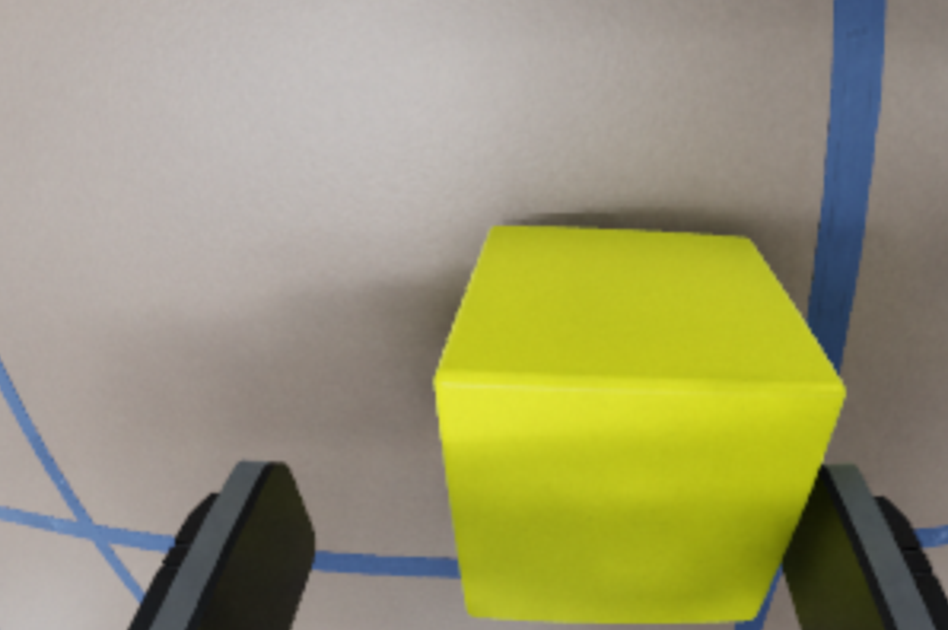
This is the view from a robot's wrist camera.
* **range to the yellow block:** 69 mm.
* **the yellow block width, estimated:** 48 mm.
